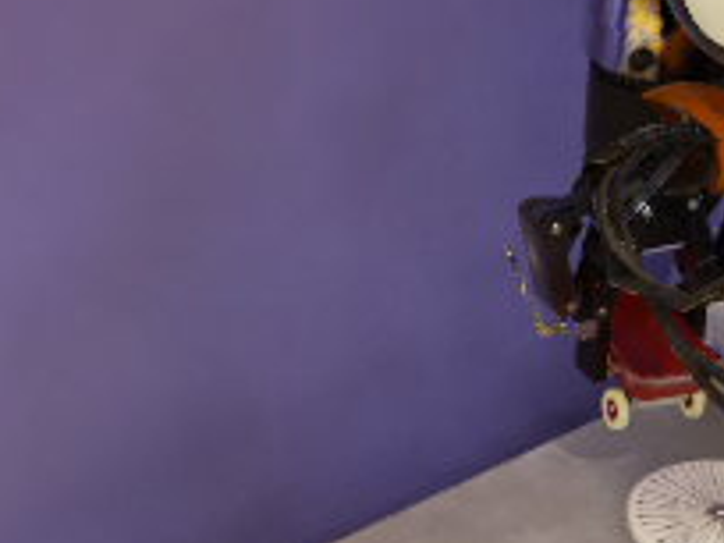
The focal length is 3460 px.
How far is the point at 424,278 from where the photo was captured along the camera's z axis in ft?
6.062

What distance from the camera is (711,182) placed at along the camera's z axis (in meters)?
1.604

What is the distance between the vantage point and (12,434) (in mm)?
1675

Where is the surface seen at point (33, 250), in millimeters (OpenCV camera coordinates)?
(-155, -10, 1634)

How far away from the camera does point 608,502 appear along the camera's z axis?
1.886 meters

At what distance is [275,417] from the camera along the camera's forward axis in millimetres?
1808

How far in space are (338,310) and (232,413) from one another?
80 millimetres

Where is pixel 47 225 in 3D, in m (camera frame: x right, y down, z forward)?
(-0.148, -0.022, 1.634)

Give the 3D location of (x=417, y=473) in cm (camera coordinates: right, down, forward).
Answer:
(3.0, 11.2, 191.3)

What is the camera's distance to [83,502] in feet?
5.677

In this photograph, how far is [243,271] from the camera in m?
1.744

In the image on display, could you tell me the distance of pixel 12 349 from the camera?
1651 mm

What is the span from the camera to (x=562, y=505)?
1.881 metres
